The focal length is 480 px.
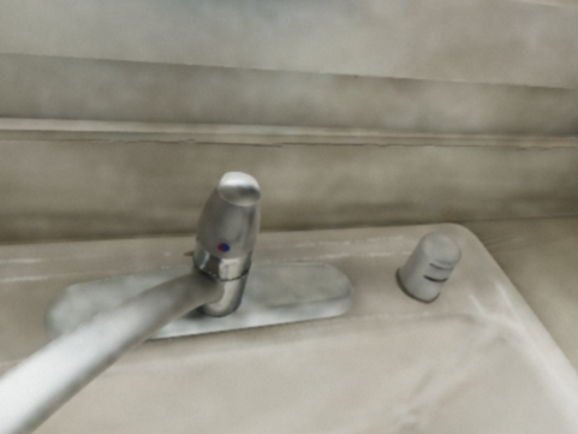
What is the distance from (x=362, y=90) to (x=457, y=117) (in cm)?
12.5

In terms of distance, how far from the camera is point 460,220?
58.1 centimetres

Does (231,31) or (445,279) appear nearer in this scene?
(231,31)

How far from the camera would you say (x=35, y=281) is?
1.243 ft

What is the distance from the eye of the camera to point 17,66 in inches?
13.89

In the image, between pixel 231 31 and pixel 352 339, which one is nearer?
pixel 231 31

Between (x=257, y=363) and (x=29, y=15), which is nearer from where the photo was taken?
(x=29, y=15)

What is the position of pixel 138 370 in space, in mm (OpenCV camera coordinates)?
(-115, 117, 360)

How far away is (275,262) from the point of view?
1.479 feet

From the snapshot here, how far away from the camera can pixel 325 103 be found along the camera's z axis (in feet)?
1.49

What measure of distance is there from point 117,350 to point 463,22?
1.227ft

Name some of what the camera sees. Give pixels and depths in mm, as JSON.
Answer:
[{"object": "faucet spout", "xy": [72, 357], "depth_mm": 200}, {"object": "grey air gap cap", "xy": [421, 275], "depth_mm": 440}, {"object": "faucet control", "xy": [236, 198], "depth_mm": 225}]

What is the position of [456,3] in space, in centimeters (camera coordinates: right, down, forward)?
(13.6, -17.4, 39.7)

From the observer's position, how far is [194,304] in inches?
11.83

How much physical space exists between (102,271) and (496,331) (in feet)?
1.20

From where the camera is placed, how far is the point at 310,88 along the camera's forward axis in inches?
17.25

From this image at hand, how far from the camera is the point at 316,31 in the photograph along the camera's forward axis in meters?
0.38

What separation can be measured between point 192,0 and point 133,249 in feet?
0.68
